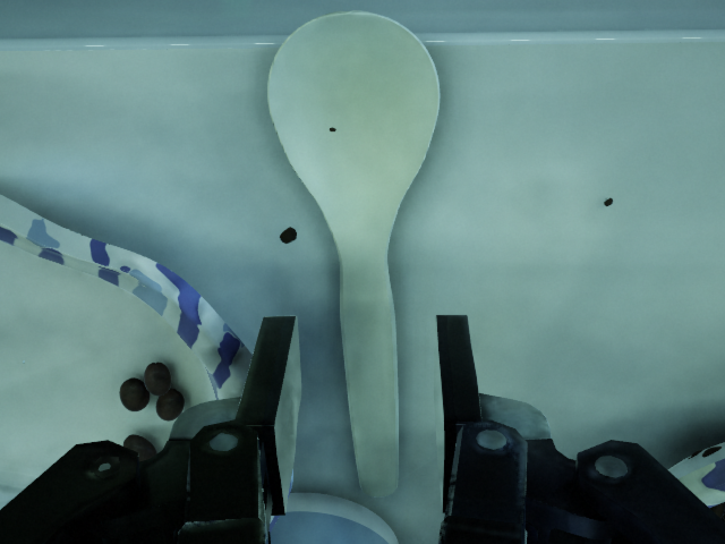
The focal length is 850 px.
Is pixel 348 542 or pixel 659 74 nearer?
pixel 659 74

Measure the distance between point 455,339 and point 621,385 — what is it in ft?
0.291

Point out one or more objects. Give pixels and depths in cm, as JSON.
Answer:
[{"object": "white plastic spoon", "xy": [358, 203], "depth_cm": 20.0}, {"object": "bean", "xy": [161, 380], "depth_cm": 23.2}]

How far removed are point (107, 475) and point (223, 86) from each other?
0.094 m

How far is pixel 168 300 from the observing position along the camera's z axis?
0.580 feet

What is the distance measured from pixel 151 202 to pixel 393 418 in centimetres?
8.9

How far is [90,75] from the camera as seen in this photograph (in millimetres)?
192

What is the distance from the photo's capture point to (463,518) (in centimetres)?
11.8

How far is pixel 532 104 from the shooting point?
0.192m

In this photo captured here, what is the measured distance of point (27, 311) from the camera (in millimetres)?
227

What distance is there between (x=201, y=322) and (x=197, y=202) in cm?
4.0

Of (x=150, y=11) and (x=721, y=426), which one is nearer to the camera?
(x=150, y=11)

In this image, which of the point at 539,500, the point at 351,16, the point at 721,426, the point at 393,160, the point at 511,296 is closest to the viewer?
the point at 539,500

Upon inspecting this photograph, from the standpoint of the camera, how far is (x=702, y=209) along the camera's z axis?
0.205m

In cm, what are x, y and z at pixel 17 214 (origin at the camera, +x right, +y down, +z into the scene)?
(-6.7, -1.1, 16.7)

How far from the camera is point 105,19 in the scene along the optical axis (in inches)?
7.86

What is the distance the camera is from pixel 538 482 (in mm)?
137

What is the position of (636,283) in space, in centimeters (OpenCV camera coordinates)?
(7.1, 0.3, 21.8)
